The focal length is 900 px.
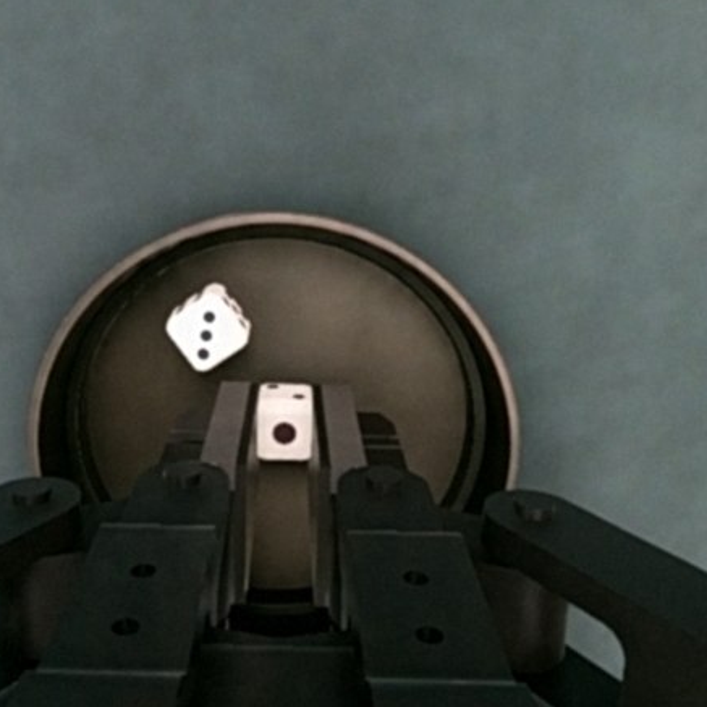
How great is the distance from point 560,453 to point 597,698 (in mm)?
69

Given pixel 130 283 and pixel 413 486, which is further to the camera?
pixel 130 283

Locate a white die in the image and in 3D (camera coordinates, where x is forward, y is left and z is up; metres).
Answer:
[194,330], at (0.148, 0.027, 0.004)

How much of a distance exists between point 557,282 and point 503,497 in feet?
0.197

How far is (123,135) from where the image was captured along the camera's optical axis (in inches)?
5.98

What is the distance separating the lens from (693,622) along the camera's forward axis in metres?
0.092

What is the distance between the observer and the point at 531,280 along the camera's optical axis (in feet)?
0.538

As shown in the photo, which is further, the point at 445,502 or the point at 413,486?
the point at 445,502

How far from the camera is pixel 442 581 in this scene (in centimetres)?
8.7

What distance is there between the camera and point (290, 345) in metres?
0.161

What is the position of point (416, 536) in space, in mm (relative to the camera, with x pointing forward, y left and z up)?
(95, -6, -19)

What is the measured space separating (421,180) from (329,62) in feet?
0.085

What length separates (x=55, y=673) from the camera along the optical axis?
0.068 meters

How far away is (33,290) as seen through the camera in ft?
0.522

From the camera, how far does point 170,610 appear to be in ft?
0.262

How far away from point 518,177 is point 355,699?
0.104m

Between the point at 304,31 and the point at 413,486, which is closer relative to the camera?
the point at 413,486

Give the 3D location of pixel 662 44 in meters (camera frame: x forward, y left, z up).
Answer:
(0.153, -0.052, 0.052)
